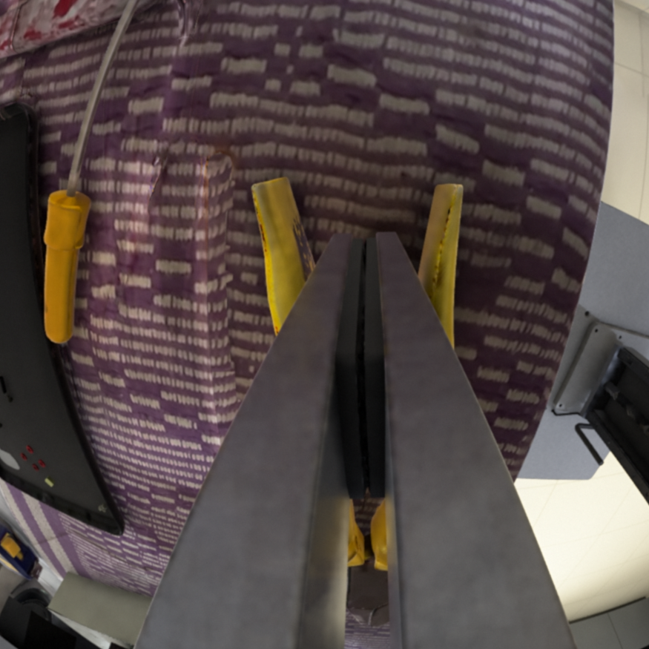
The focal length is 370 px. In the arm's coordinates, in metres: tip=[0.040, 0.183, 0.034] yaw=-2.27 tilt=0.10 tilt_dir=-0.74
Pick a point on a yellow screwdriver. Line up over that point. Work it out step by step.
Yellow screwdriver: at (57, 274)
Where the gripper would land: (366, 266)
Offset right in the image ≈ -0.097 m
Offset up in the image ≈ 0.006 m (as if seen from straight overhead; perspective puts the point's pixel below the landing spot)
Image right, in the arm's axes = (cos(yaw), sin(yaw)) = (cos(-2.27), sin(-2.27)) = (-0.644, -0.765)
Image up, in the arm's axes = (-sin(yaw), cos(yaw)) = (0.765, -0.644)
Move = offset right * image right + offset up * image up = -0.097 * (-0.644, -0.765) + 0.006 * (0.765, -0.644) = (0.067, 0.070) m
Target = tip + move = (0.040, 0.183) + (0.067, 0.070) = (0.107, 0.253) m
Distance to move = sqrt(0.067^2 + 0.070^2) = 0.097 m
Lined up already (within 0.02 m)? 0.097 >= 0.02, so no
